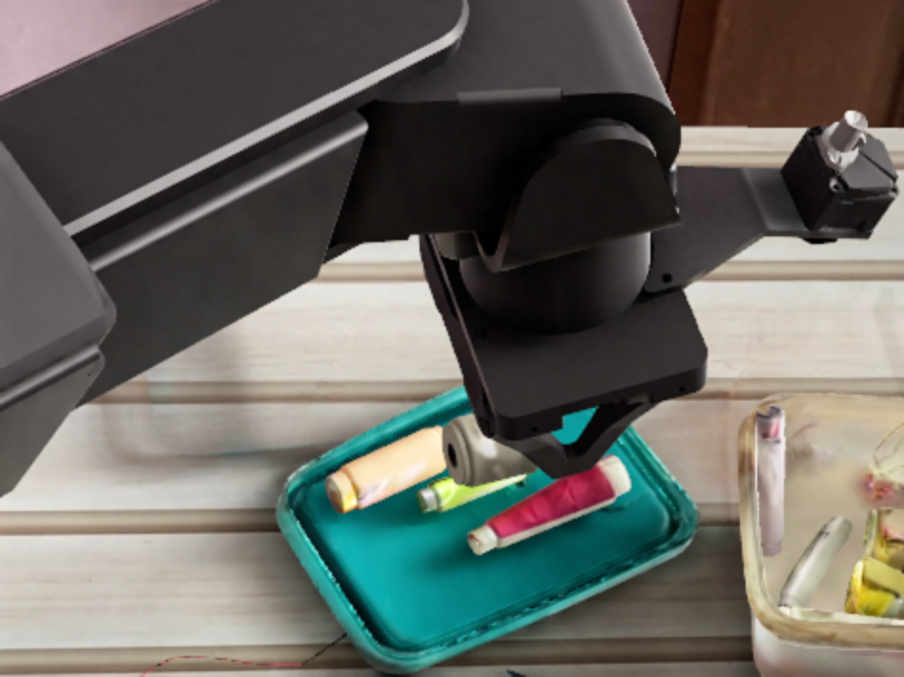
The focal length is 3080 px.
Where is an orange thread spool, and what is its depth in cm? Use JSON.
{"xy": [412, 466], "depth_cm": 107.2}
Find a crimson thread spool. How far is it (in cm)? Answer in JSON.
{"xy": [531, 519], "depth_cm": 106.5}
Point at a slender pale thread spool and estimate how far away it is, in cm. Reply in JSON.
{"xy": [809, 559], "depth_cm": 107.8}
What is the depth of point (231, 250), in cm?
77.2
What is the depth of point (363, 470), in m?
1.06
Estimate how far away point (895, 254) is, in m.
1.19
